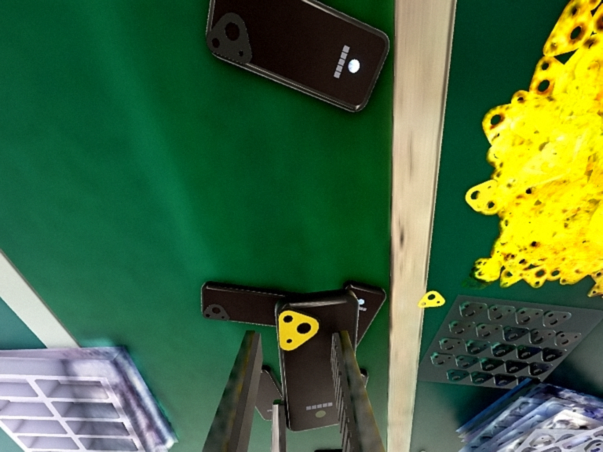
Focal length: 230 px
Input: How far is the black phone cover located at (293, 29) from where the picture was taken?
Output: Estimated at 14.1 cm.
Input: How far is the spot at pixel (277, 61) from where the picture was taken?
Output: Estimated at 14.9 cm.
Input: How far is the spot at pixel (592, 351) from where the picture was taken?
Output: Estimated at 27.6 cm.
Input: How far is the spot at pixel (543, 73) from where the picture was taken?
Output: Estimated at 15.5 cm.
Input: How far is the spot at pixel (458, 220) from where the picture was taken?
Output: Estimated at 20.4 cm.
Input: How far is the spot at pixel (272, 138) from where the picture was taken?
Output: Estimated at 17.7 cm.
